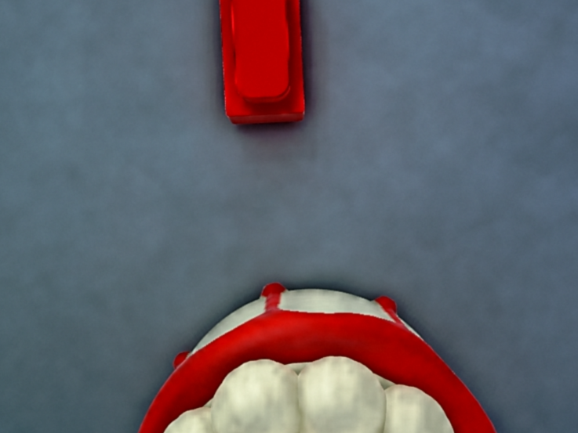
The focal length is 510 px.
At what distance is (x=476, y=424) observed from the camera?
0.082 metres

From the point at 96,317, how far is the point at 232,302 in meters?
0.031

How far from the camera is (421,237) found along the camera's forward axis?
11.2 centimetres

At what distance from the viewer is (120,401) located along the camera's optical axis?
11.4 cm

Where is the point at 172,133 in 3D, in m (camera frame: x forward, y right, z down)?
(0.112, -0.026, -0.018)

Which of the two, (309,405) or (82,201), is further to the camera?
(82,201)

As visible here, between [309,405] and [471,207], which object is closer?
[309,405]

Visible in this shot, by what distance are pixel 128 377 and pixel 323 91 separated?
0.077 m

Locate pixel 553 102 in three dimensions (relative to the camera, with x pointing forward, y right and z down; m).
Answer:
(0.111, 0.058, -0.025)

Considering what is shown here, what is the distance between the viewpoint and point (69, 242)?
0.371 feet

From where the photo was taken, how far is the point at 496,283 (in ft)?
0.368

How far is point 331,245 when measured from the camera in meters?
0.112

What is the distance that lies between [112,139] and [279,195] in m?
0.039

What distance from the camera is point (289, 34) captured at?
101 millimetres

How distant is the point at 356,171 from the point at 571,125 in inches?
1.90

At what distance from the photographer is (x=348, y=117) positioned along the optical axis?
112 mm

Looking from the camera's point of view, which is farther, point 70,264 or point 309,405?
point 70,264

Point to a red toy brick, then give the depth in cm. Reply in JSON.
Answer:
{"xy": [267, 77], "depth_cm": 9.8}
